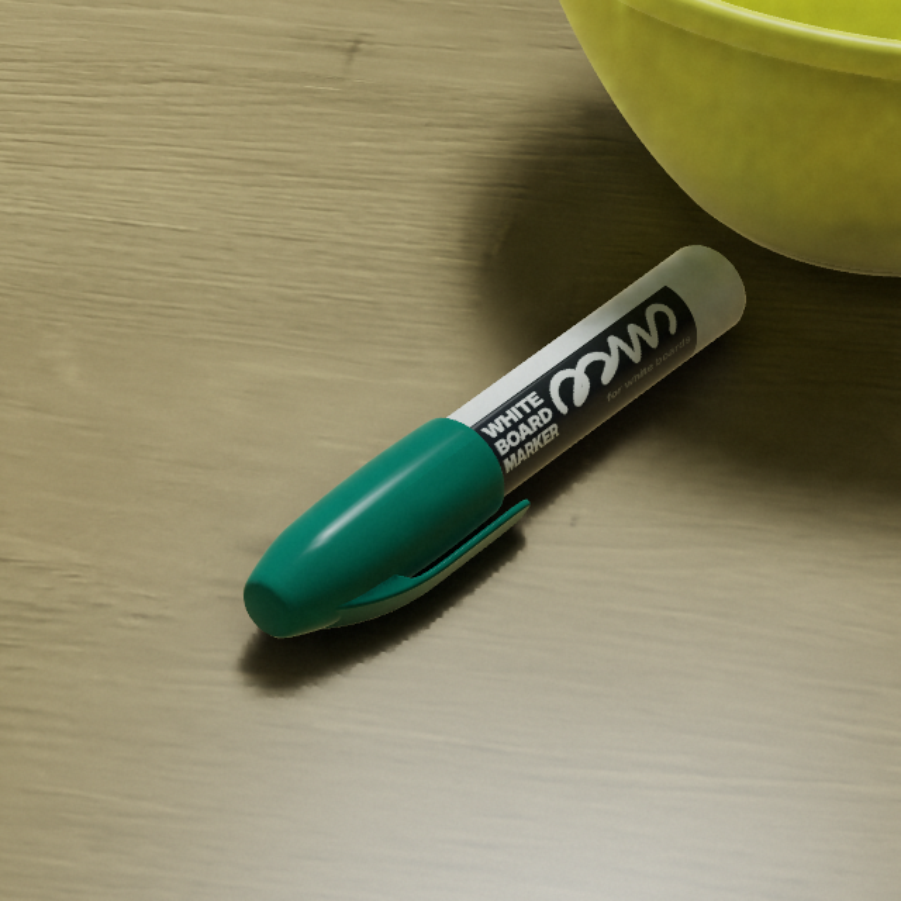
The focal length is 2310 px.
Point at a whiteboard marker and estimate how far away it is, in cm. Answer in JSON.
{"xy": [601, 362], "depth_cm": 41.5}
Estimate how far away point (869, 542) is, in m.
0.40
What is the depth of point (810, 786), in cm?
35.8
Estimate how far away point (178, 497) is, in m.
0.41
